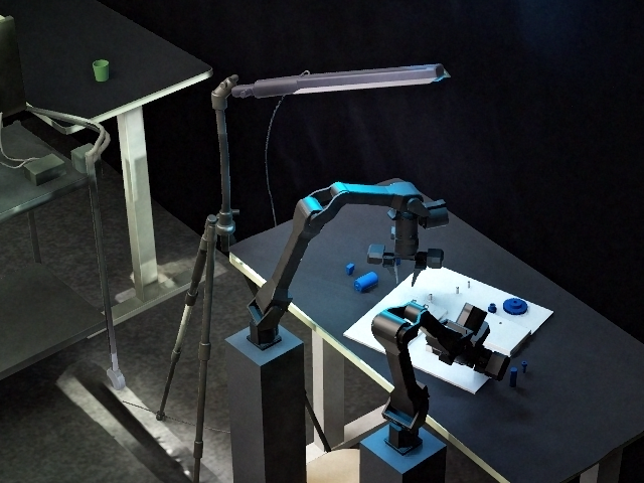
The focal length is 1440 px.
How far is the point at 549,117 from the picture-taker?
4095 millimetres

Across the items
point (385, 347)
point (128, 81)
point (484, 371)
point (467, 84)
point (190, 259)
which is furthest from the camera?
point (190, 259)

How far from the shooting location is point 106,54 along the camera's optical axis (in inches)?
190.21

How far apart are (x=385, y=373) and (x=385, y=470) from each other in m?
0.304

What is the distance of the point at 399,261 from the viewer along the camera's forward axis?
3.853m

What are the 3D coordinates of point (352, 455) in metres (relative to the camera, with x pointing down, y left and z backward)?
(0.602, -0.086, -4.066)

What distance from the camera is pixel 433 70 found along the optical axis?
10.934 feet

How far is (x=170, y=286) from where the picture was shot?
204.16 inches

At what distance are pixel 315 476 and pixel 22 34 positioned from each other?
1947 mm

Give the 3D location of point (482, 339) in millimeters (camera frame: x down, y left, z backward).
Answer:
(229, -375, -3373)

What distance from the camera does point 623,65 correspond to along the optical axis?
379.7 cm

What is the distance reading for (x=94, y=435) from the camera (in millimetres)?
4585

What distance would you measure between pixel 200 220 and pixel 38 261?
823 mm

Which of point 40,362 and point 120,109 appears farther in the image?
point 40,362

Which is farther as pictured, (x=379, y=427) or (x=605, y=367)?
(x=379, y=427)

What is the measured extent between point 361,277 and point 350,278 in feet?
0.184

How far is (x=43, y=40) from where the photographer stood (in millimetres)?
4920
